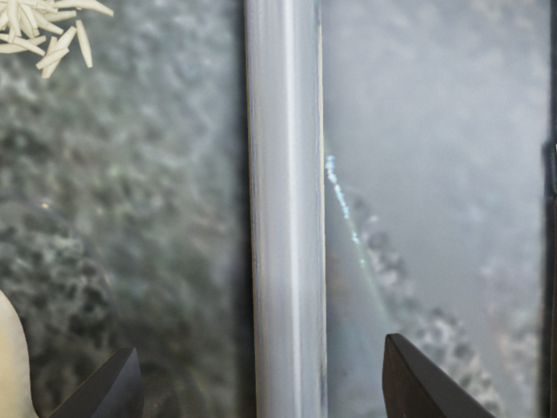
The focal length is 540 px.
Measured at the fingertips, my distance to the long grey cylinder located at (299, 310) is 2.2 inches.
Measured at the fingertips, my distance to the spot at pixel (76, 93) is 4.5 inches.
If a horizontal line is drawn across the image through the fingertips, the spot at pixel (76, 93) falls above it.
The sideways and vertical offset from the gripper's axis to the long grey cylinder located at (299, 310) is 0.4 inches to the right and 1.1 inches down.
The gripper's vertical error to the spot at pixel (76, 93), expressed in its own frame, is 1.0 inches up.
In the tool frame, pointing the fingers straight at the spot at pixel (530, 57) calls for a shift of 3.6 inches to the right and 1.4 inches up.
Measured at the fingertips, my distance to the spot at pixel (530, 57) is 5.5 inches.
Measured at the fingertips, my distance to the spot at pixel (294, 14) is 3.8 inches.
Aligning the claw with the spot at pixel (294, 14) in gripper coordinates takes 0.4 inches to the right and 2.1 inches up.
